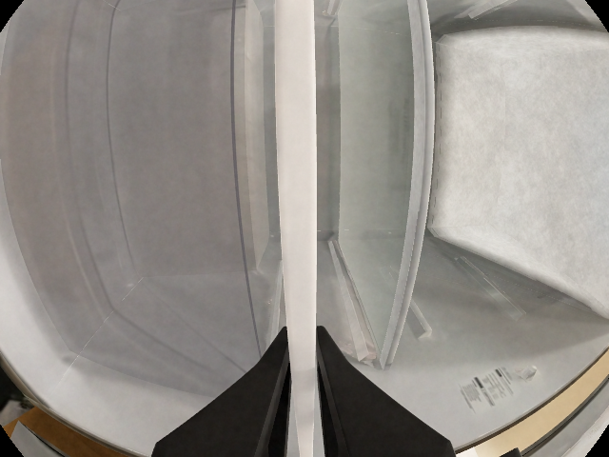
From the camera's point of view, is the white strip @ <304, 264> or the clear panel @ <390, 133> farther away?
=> The clear panel
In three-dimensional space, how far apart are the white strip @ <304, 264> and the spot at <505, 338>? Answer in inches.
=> 12.6 in
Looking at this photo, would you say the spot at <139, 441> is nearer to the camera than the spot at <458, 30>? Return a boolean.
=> True
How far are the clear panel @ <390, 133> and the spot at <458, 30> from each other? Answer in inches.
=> 15.7 in
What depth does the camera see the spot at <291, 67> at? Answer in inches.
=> 1.5 in
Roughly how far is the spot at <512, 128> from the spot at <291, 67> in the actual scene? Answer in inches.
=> 26.2 in
